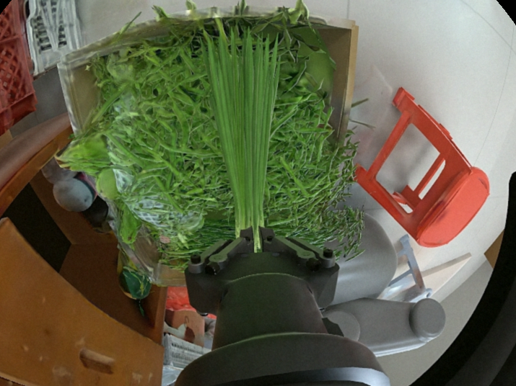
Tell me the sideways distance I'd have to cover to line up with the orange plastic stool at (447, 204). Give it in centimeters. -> 38.0 cm to the right
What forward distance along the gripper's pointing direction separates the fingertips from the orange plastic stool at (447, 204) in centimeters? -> 6.6 cm
